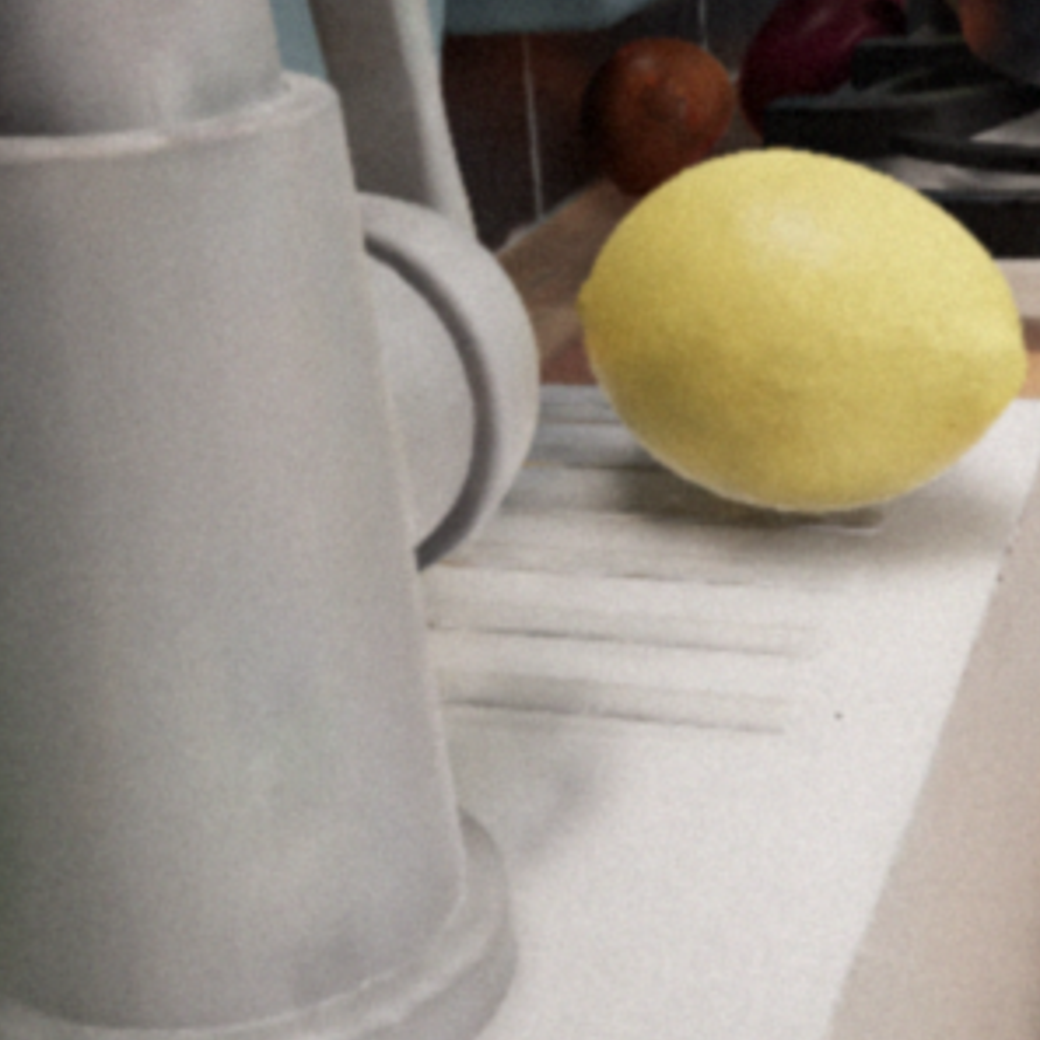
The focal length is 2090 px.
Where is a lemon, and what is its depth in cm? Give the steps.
Position in the image: (793, 397)
Edges: (654, 189), (941, 475)
Apparent span = sqrt((941 - 654)**2 + (475 - 189)**2) = 405 px
True span ~ 5.0 cm
Distance from the camera = focal length * true span / apparent span = 2090 * 5.0 / 405 = 25.8 cm
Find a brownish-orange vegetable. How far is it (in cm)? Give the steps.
Position in the image: (674, 82)
Edges: (587, 150), (724, 68)
Apparent span = sqrt((724 - 587)**2 + (150 - 68)**2) = 160 px
True span ~ 3.4 cm
Distance from the camera = focal length * true span / apparent span = 2090 * 3.4 / 160 = 44.4 cm
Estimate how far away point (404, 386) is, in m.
0.174
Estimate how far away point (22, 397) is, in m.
0.147
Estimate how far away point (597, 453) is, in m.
0.294
